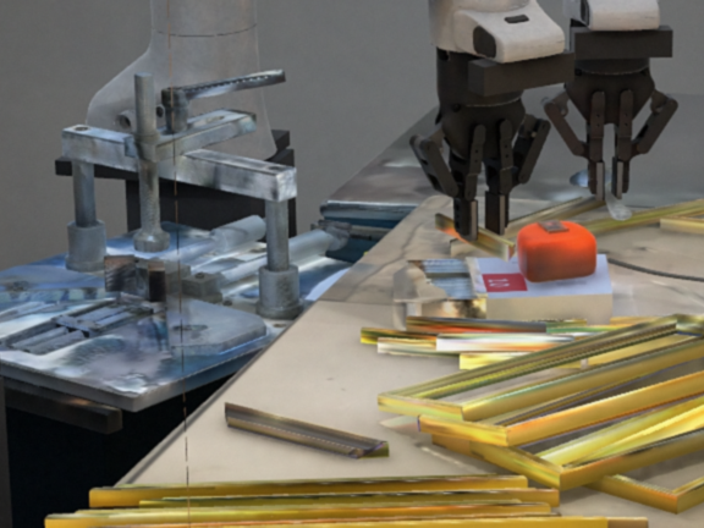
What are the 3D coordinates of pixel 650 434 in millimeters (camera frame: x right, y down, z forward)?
(240, 137, 2638)

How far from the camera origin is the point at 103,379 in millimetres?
2942

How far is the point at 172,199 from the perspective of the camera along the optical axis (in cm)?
346.5

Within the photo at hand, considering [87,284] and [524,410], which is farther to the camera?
[87,284]

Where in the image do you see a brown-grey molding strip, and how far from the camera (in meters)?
[243,423], 2.696 meters

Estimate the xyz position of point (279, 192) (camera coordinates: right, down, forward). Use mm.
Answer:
(-68, -66, 3062)

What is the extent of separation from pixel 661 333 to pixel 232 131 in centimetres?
54.4

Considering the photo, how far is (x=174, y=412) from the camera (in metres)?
3.035

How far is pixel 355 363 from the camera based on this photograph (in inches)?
112.51

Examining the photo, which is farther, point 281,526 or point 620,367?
point 620,367

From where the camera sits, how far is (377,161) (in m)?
3.644

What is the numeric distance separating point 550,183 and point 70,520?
1.165 m

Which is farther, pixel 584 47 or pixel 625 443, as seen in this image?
pixel 584 47

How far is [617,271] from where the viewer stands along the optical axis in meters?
3.091

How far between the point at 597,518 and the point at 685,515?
4.16 inches

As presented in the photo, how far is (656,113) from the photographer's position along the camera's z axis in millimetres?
3083

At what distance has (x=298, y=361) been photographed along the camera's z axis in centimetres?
286.8

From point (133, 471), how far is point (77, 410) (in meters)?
0.310
